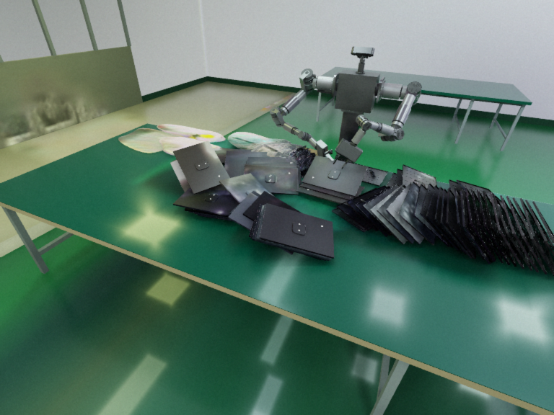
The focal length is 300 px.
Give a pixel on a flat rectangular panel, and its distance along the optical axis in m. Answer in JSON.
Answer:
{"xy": [344, 179], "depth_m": 1.963}

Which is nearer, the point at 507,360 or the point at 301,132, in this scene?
the point at 507,360

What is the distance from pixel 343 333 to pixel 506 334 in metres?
0.636

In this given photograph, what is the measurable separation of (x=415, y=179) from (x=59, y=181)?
96.54 inches

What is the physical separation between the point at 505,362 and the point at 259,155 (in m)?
1.749

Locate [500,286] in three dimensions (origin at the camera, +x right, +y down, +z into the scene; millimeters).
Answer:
(1024, 361, 1363)

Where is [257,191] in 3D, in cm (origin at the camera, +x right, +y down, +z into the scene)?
(-11.9, -10.1, 186.3)

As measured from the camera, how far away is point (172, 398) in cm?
163.3

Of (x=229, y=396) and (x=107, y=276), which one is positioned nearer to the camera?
(x=229, y=396)

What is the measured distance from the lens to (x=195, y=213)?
1723 millimetres

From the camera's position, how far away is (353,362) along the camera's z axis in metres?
1.822

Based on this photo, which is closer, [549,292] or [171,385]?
[549,292]

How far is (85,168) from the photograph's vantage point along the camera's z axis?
218.4 cm

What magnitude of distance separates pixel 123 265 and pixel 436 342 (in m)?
2.267

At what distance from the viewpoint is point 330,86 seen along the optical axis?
2276 millimetres

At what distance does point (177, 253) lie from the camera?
4.869 feet

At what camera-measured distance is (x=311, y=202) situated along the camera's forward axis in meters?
1.900

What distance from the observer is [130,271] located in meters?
2.383
